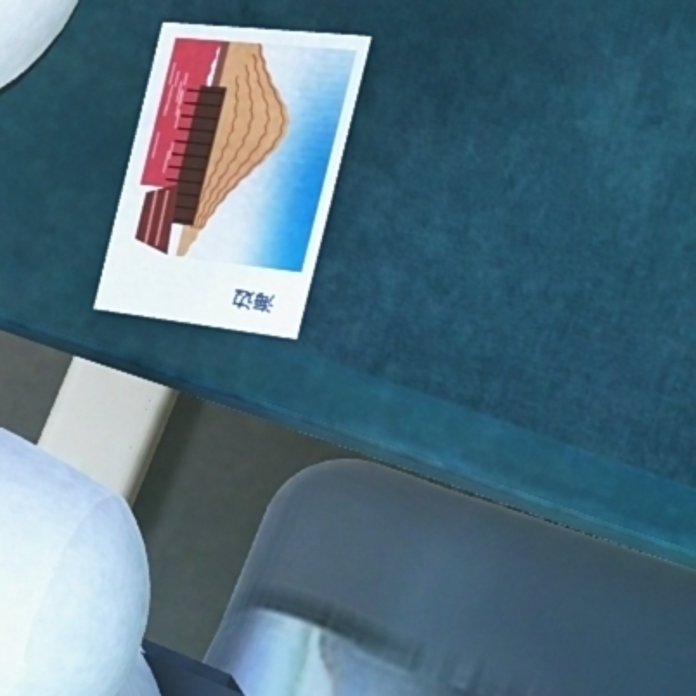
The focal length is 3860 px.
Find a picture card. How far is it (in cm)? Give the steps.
Pixel: (267, 172)
Edges: (196, 323), (267, 29)
Span in the image = √((267 - 196)² + (323 - 29)²) = 302 px
Real span ≈ 14.2 cm
Depth = focal length · real span / span in the image = 3860 · 14.2 / 302 = 181.5 cm
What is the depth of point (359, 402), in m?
1.674
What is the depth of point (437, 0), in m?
1.725
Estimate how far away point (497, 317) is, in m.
1.672
